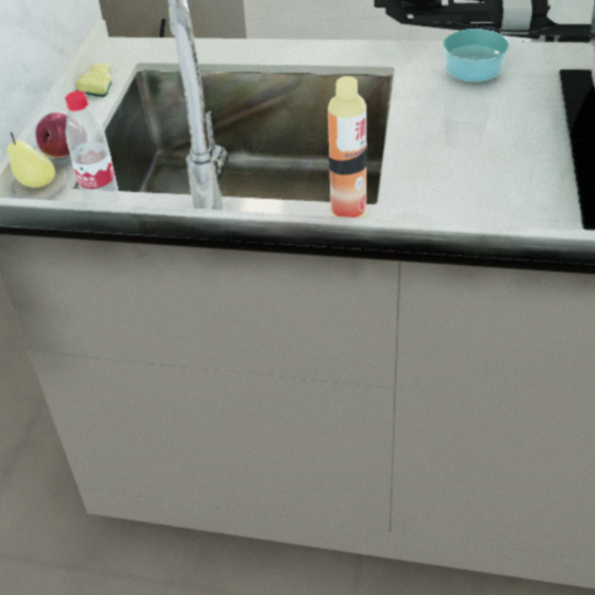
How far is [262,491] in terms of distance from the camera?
1727mm

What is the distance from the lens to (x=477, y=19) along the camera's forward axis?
65.51 inches

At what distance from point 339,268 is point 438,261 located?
14.1 cm

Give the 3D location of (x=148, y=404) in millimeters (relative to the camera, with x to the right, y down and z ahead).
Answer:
(-272, 194, 1586)

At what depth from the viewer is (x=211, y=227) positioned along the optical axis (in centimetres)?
125.2

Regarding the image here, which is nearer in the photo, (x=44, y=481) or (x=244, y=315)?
(x=244, y=315)

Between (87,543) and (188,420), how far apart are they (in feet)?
1.521

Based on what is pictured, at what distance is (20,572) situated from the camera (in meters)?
1.815

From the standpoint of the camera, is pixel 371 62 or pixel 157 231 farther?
pixel 371 62

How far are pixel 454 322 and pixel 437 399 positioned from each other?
0.180 m

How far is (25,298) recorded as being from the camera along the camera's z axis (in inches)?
56.28

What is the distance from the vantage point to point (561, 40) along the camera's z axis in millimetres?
1729

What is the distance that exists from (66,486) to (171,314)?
2.472 ft

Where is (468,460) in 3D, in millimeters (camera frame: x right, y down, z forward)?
(287, 275, 1549)

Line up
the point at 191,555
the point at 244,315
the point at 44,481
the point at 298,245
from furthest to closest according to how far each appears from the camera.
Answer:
the point at 44,481
the point at 191,555
the point at 244,315
the point at 298,245

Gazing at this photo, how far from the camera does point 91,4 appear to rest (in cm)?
165.9

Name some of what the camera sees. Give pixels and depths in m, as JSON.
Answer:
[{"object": "water bottle", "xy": [88, 166], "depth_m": 1.252}, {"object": "pear", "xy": [25, 161], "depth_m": 1.323}, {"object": "faucet", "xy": [210, 169], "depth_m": 1.231}, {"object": "blue bowl", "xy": [458, 49], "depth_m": 1.570}]

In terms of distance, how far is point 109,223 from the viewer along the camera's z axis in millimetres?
1276
